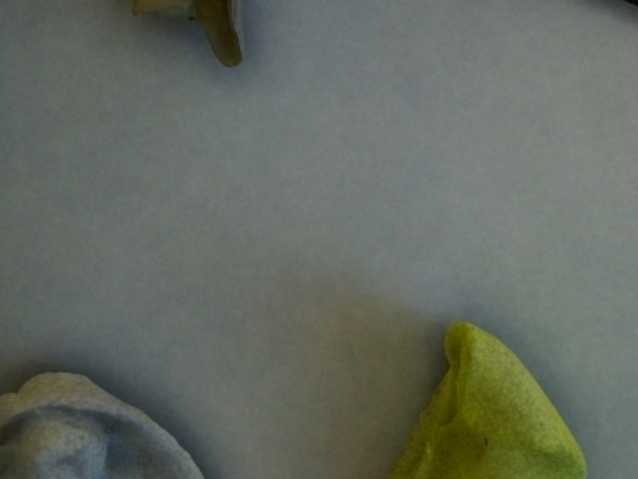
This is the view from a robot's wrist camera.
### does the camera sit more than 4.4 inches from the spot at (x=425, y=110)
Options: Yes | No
Yes

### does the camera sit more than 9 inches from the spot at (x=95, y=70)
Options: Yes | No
Yes

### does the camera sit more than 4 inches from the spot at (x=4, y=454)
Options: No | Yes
Yes

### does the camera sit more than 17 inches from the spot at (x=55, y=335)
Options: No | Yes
No

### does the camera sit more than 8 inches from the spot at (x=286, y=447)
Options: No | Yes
Yes

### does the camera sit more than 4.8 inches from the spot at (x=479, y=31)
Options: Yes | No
Yes

